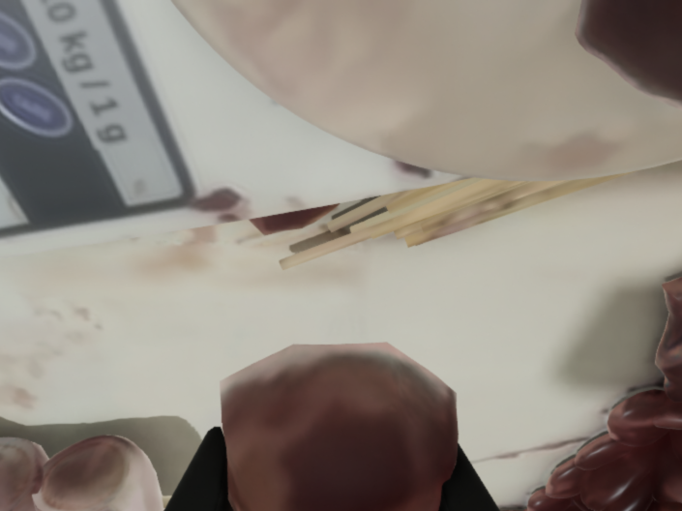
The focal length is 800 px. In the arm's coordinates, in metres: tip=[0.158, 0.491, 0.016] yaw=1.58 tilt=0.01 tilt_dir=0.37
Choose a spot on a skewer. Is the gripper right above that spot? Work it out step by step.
Skewer: at (561, 191)
Spot straight below the gripper: (323, 193)
Gap right in the image: about 0.057 m
Gap up in the image: about -0.015 m
Image right, in the arm's axes = (cos(yaw), sin(yaw)) = (cos(1.58), sin(1.58)) = (-0.009, 1.000)
Image up, in the arm's axes = (-sin(yaw), cos(yaw)) = (-1.000, -0.009)
Move = gap right * image right + gap up * image up = 0.057 * (-0.009, 1.000) + (-0.015) * (-1.000, -0.009) = (0.014, 0.057) m
Goal = tip + move = (0.158, 0.491) + (0.014, 0.057) = (0.172, 0.548) m
Length of the move = sqrt(0.014^2 + 0.057^2) = 0.059 m
Lined up (within 0.02 m)? 0.059 >= 0.02, so no
